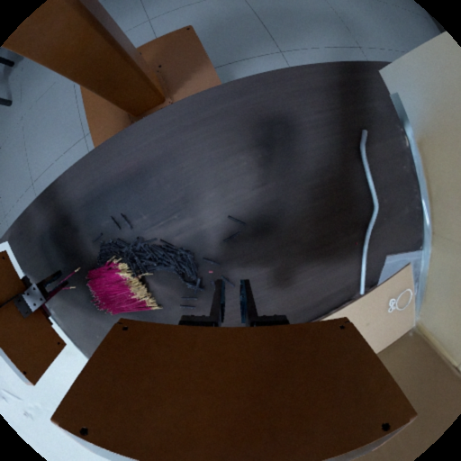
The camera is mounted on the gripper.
Am I, at my fingertips, closer than 80 cm to the flat cardboard sheet seen at (384, 323)?
Answer:
yes
How far off is the white cable from the hand's fingertips?
Answer:
22.6 cm
For the fingers to point straight at the point at (215, 257), how much horizontal and vertical travel is needed?
Answer:
2.2 cm to the left, 1.3 cm up
Robot self-check: advance 3 cm in gripper direction; still short of the point at (266, 285)?
Answer:
yes
What planar move lines the claw up with the point at (69, 308), no forward motion?
Answer:
31.3 cm to the left, 10.6 cm down
Sideways distance, fingertips to the point at (266, 285)?
Answer:
4.6 cm to the right
